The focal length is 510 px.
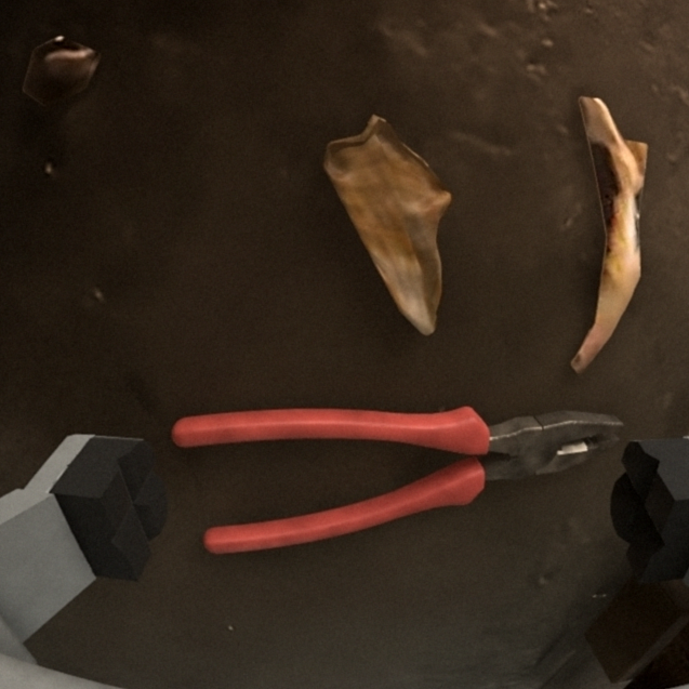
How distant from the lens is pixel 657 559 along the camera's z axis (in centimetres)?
6.0

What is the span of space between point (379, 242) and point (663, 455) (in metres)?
0.13

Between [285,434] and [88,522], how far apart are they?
0.14 metres

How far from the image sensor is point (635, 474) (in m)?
0.07

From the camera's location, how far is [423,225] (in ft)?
0.58

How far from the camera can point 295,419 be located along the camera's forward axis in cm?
20.3

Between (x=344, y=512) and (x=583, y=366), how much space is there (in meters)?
0.13

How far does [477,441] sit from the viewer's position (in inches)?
8.49

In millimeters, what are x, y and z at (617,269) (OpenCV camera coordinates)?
(117, -34, 199)

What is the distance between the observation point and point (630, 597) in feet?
1.02

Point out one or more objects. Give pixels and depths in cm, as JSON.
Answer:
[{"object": "jagged tapering shard", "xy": [409, 193], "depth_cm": 17.4}, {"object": "small pebble", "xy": [66, 74], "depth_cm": 14.2}, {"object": "long thin curved scrap", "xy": [620, 211], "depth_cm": 18.8}, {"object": "red handled pliers", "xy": [525, 444], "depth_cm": 22.3}]

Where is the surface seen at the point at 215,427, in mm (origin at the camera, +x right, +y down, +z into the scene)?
(-51, 32, 198)

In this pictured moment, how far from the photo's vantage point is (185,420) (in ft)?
0.66

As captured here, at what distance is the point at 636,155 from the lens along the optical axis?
177 millimetres
